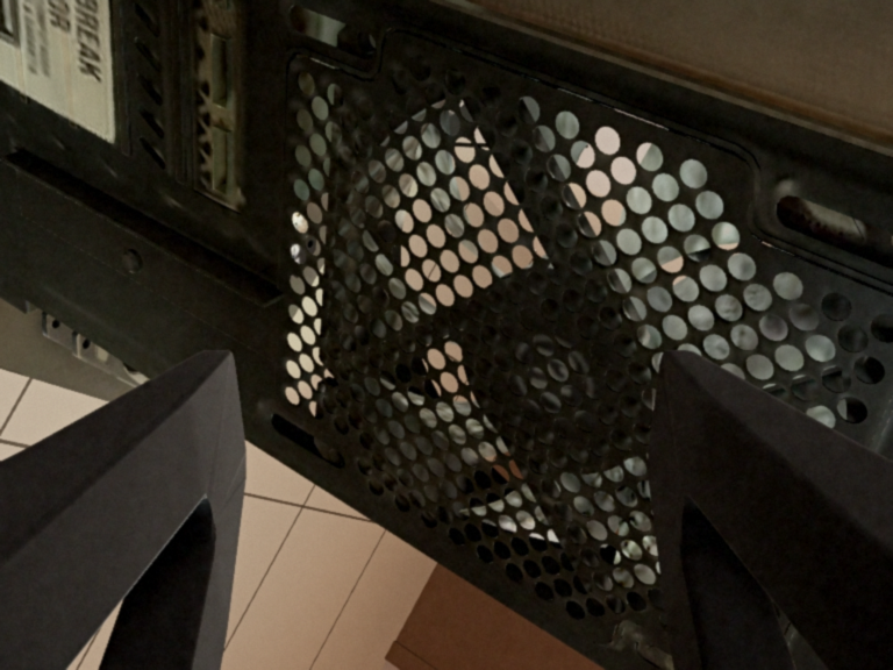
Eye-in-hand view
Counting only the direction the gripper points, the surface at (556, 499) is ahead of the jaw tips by eighty-four millimetres.
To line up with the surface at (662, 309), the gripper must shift right.
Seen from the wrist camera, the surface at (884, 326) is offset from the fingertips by sixty-eight millimetres to the right.
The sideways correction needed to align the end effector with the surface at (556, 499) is twenty-three millimetres to the right.
